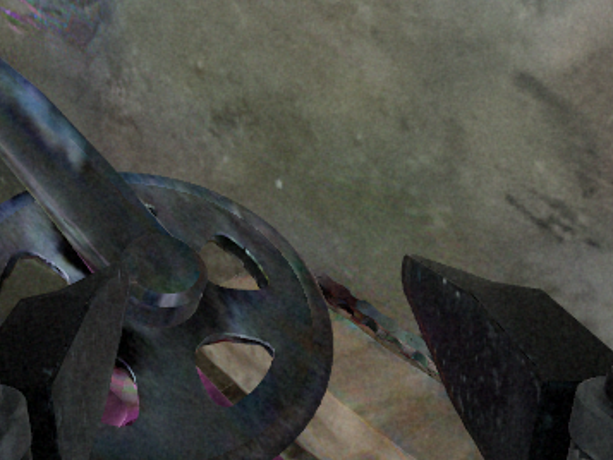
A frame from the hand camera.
* **foreground pick, pixel [526, 428] vs pixel [105, 416]:** Pixel [526, 428].
* **lens-to-pixel [435, 426] distance:** 48.3 centimetres.
* **camera range to pixel [478, 338]:** 9.6 centimetres.
* **pixel [526, 428] to pixel [435, 426] straight line:** 42.6 centimetres.
* **depth diff pixel [174, 289] - pixel [497, 309]:** 11.3 centimetres.
* **pixel [109, 201] depth:** 22.7 centimetres.
